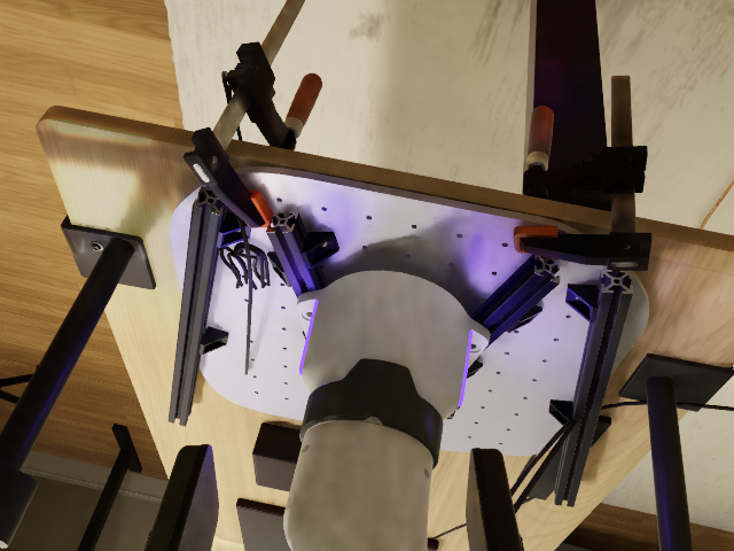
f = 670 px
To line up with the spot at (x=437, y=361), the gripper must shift right.
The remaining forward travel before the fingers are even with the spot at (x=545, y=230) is 39.5 cm.
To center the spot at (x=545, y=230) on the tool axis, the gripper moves 15.3 cm to the right and 12.7 cm down.
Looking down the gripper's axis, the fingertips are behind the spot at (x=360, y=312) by 38.6 cm.
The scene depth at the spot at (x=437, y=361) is 57.6 cm.
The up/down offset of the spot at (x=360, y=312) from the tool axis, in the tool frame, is 20.2 cm down.
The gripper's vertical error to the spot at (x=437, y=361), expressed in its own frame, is 23.4 cm down.
